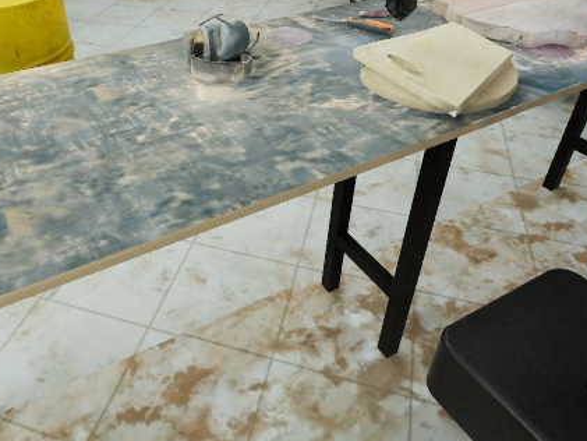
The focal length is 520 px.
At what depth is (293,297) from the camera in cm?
204.5

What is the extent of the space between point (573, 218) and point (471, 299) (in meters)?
0.767

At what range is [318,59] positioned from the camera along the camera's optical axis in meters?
1.229

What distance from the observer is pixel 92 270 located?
27.69 inches

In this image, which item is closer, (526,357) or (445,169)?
(445,169)

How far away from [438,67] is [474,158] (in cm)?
183.6

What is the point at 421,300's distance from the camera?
2.092 meters

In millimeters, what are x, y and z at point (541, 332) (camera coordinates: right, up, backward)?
(679, -299, -1619)

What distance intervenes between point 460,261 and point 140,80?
1605mm

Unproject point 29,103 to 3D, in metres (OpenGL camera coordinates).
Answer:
(-0.548, 0.240, -0.999)

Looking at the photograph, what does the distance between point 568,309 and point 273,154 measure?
118.9 cm

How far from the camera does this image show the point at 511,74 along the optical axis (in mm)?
1157

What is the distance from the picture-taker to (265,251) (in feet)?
7.262

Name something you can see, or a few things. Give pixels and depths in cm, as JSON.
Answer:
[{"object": "ear defenders", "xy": [197, 39], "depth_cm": 110.5}, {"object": "round wooden board", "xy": [398, 94], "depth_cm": 106.6}, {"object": "pale board", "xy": [449, 53], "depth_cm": 117.2}]

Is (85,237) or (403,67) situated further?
(403,67)

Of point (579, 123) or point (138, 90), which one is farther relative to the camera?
point (579, 123)

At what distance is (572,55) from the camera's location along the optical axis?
4.269 ft

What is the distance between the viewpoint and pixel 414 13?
149.8 cm
